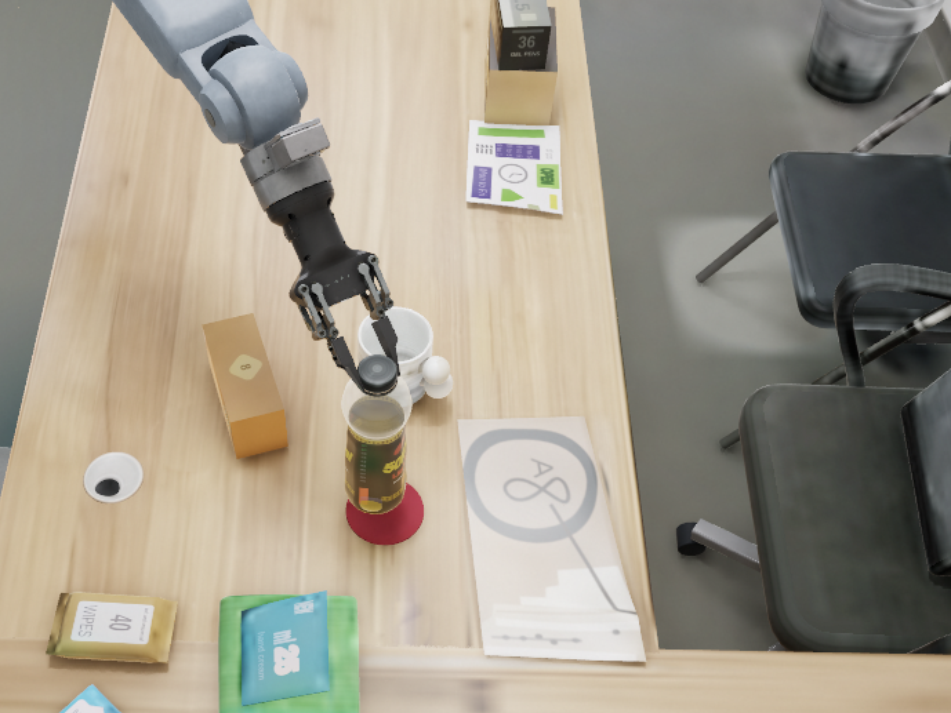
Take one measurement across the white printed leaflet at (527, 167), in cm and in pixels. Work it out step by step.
Real size ≈ 13.3 cm
Edge pixels: (468, 164), (560, 170)
Size in the image = √((560 − 468)² + (170 − 164)²) = 92 px
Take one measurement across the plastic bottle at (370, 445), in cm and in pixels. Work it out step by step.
Real size ≈ 6.5 cm
Edge pixels: (346, 447), (407, 444)
Size in the image = √((407 − 346)² + (447 − 444)²) = 61 px
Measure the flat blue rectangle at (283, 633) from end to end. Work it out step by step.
Real size ≈ 11.2 cm
Edge pixels: (283, 599), (285, 698)
Size in the image = √((285 − 283)² + (698 − 599)²) = 99 px
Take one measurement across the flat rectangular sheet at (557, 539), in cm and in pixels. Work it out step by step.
Real size ≈ 16.6 cm
Edge pixels: (472, 549), (614, 533)
Size in the image = √((614 − 472)² + (549 − 533)²) = 143 px
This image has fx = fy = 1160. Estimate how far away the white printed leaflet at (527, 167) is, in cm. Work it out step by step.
Depth = focal length × real size ÷ size in the image = 1160 × 13.3 ÷ 92 = 167.7 cm
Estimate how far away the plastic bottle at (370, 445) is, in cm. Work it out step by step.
Depth = focal length × real size ÷ size in the image = 1160 × 6.5 ÷ 61 = 123.6 cm
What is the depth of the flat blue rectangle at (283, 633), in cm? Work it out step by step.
Depth = focal length × real size ÷ size in the image = 1160 × 11.2 ÷ 99 = 131.2 cm
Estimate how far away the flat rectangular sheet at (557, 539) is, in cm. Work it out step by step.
Depth = focal length × real size ÷ size in the image = 1160 × 16.6 ÷ 143 = 134.7 cm
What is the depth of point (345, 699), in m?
1.20
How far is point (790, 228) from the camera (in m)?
2.13
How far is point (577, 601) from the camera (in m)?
1.29
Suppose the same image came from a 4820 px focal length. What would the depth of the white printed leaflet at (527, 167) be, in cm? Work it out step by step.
Depth = focal length × real size ÷ size in the image = 4820 × 13.3 ÷ 92 = 696.8 cm
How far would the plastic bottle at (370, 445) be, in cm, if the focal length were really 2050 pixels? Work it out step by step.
Depth = focal length × real size ÷ size in the image = 2050 × 6.5 ÷ 61 = 218.4 cm
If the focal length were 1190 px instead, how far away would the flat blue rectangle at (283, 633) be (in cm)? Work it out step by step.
Depth = focal length × real size ÷ size in the image = 1190 × 11.2 ÷ 99 = 134.6 cm
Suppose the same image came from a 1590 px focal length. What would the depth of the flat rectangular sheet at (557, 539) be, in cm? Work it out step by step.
Depth = focal length × real size ÷ size in the image = 1590 × 16.6 ÷ 143 = 184.6 cm
